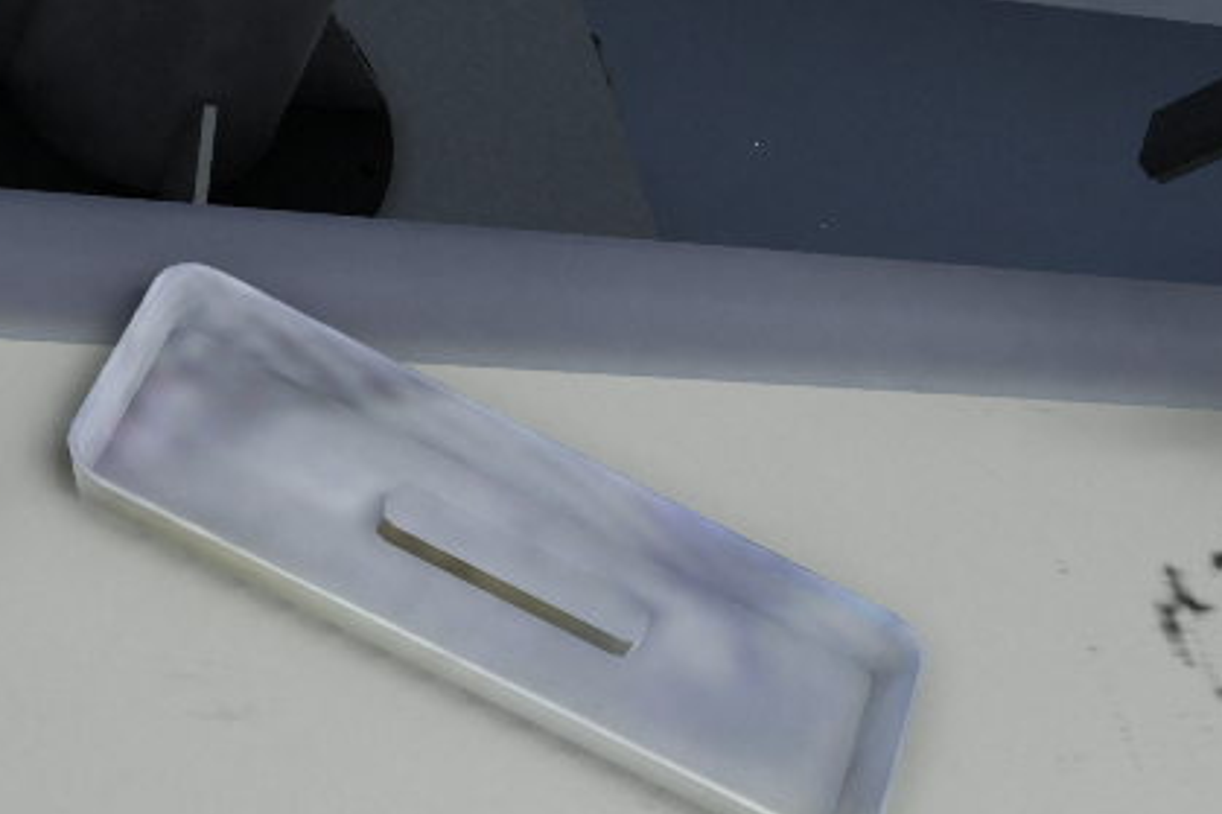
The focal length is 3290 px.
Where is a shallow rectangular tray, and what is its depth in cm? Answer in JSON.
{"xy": [231, 450], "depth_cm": 84.1}
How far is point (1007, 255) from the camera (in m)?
2.262
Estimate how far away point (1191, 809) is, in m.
0.908
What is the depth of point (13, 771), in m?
0.759
